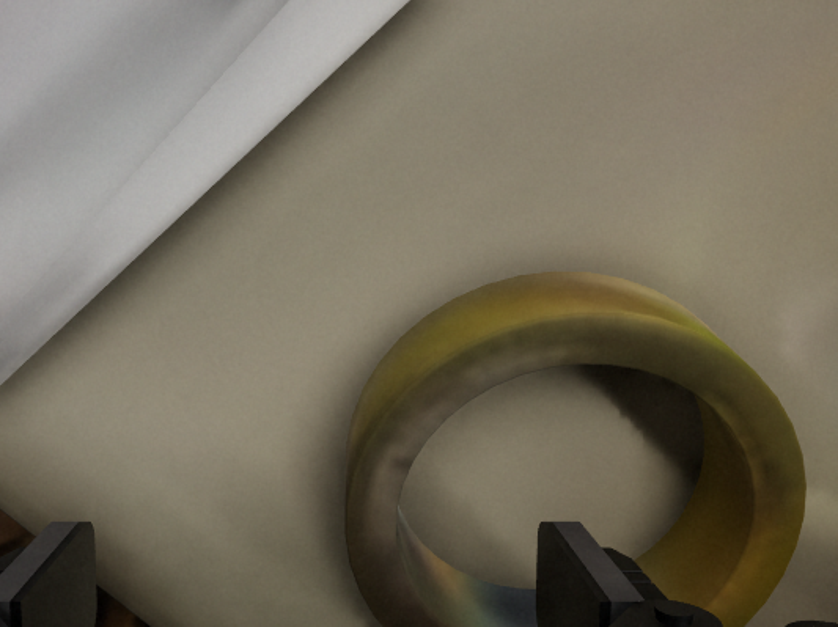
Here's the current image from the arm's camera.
[INFO] fingertips to the spot at 447,327: 2.0 inches.
[INFO] measured fingertip distance to the spot at 643,566: 3.3 inches.
[INFO] tool tip to the spot at 727,577 along axis: 0.4 inches.
[INFO] side offset from the jaws to the spot at 727,577: Right by 3.3 inches.
